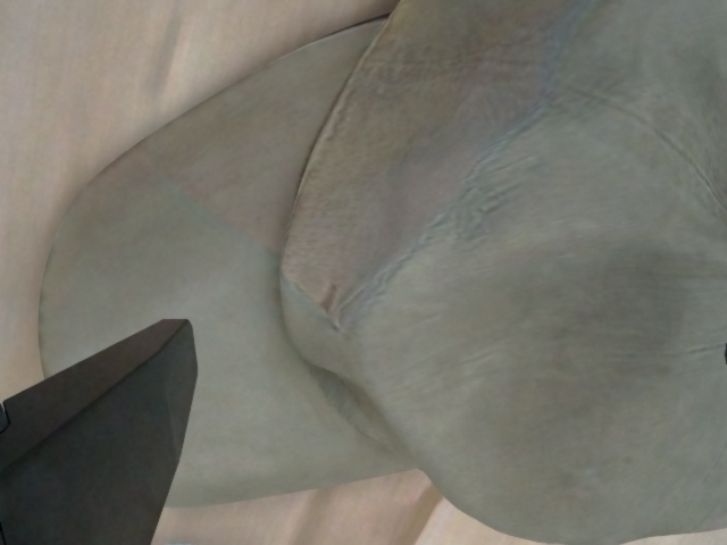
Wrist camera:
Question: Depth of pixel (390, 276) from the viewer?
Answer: 16.6 cm

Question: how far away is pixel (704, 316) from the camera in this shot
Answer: 15.8 cm

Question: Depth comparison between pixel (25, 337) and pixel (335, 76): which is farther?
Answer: pixel (25, 337)

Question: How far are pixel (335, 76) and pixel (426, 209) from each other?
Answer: 5.7 cm

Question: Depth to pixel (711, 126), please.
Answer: 15.2 cm

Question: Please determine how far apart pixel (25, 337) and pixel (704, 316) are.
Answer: 21.4 cm

